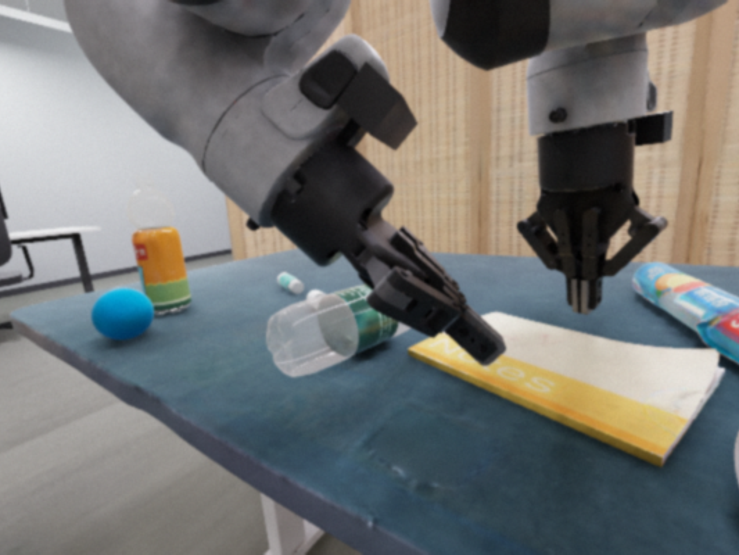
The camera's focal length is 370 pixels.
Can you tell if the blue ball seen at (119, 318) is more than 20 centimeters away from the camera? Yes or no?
Yes

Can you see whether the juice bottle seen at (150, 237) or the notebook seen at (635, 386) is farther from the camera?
The juice bottle

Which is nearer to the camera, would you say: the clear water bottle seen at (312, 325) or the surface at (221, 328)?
The clear water bottle seen at (312, 325)

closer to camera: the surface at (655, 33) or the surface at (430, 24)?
The surface at (655, 33)

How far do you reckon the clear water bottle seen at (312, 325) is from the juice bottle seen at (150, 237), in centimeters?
35 centimeters

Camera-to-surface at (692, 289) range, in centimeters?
37 centimeters

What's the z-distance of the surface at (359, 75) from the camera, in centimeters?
19 centimeters

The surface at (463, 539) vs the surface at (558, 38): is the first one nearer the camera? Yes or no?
Yes

